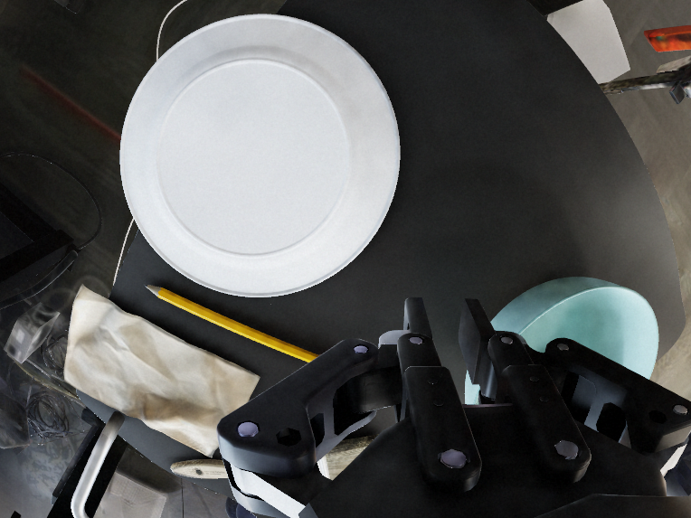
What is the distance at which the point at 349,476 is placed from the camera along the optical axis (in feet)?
0.24

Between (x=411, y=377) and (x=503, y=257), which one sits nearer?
(x=411, y=377)

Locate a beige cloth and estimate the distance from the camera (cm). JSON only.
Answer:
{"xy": [155, 381], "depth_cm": 28.8}

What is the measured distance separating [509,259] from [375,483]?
0.790 feet

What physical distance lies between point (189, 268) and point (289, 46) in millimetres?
164

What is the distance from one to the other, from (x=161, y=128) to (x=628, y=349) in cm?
40.0

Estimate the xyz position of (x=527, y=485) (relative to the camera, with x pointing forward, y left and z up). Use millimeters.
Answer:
(65, -37, -47)

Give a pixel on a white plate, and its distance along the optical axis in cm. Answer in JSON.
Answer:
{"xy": [228, 194], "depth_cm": 23.6}

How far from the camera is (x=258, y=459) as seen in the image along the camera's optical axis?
0.08 m

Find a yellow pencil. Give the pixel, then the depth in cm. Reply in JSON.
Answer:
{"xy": [250, 332], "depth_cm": 27.3}

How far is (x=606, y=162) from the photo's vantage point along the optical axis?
253mm

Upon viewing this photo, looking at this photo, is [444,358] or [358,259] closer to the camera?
[358,259]

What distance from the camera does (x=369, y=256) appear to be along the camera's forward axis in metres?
0.27

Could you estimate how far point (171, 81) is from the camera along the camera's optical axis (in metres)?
0.21

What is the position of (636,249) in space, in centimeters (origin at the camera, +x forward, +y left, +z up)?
(28.0, -26.1, 0.9)

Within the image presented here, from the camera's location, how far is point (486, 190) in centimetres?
25.7

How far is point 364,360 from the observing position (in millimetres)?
114

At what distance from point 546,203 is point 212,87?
24.7 centimetres

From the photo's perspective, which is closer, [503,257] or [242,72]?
[242,72]

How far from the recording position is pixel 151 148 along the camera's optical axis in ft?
0.74
